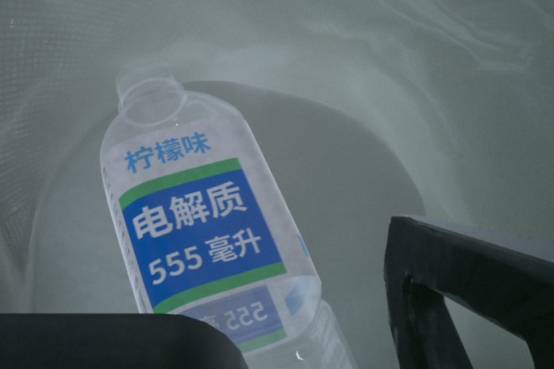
**Determine the left-right offset of the spot at x=233, y=133 from the fingertips.**
1.3 centimetres to the right.

**What's the distance between the gripper's fingertips and the spot at x=121, y=230?**
12.2 centimetres.

**to point at the spot at x=240, y=259 how must the gripper move in left right and up down**
1.4 centimetres to the right / 5.4 centimetres down.

**Tell me how much farther the gripper must advance to line up with the spot at x=233, y=133.**
13.1 centimetres.

